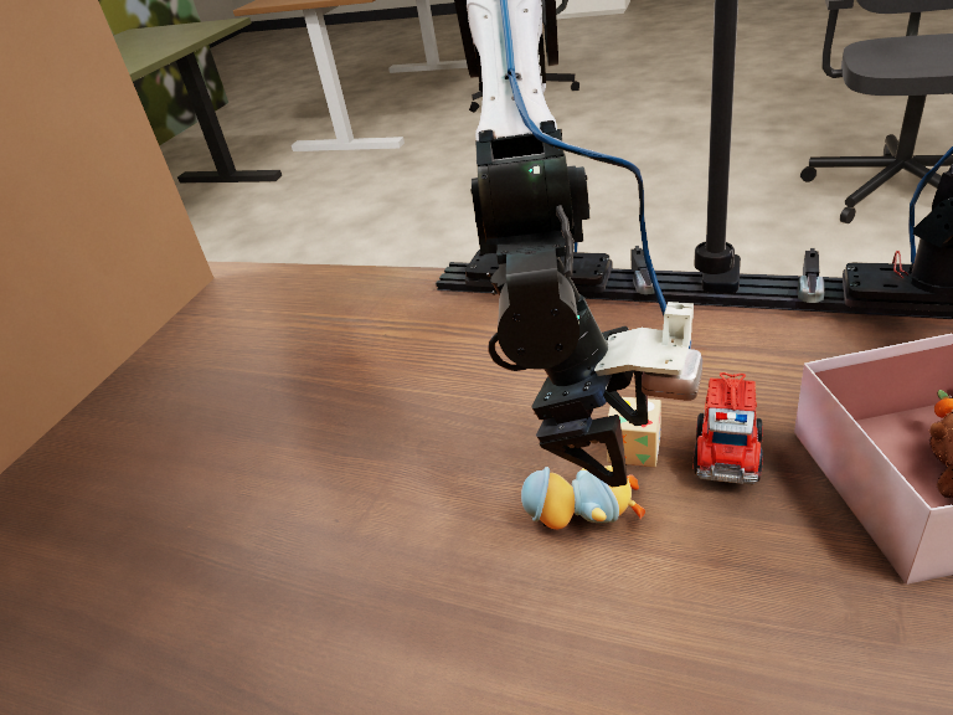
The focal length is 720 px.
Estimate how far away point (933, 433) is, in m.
0.661
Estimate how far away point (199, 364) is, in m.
1.007
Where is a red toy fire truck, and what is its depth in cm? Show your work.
Location: (725, 456)
Opposite edges: (697, 424), (762, 431)
Size in the image = sqrt((762 - 697)^2 + (431 - 424)^2) = 65 px
Physical size ≈ 6.2 cm
Depth = focal length * physical size / size in the image = 720 * 6.2 / 65 = 68.7 cm
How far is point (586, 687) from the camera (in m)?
0.558
